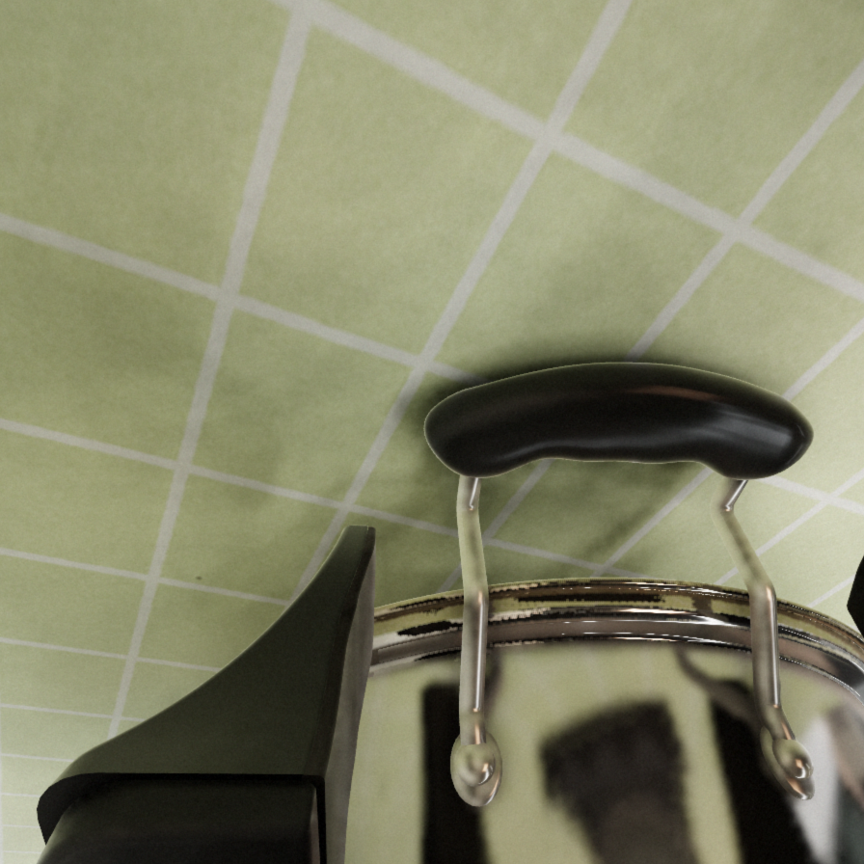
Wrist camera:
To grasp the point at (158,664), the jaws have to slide left.
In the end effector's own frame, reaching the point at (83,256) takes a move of 99 mm to the left, 61 mm up and 7 mm forward.
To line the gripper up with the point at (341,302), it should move 56 mm to the left and 52 mm up.
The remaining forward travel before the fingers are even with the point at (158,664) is 53 mm.
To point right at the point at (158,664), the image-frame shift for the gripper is down.
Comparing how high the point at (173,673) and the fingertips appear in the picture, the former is lower.
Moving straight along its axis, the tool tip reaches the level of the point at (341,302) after 11 mm.
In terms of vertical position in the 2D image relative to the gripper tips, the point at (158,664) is further down.
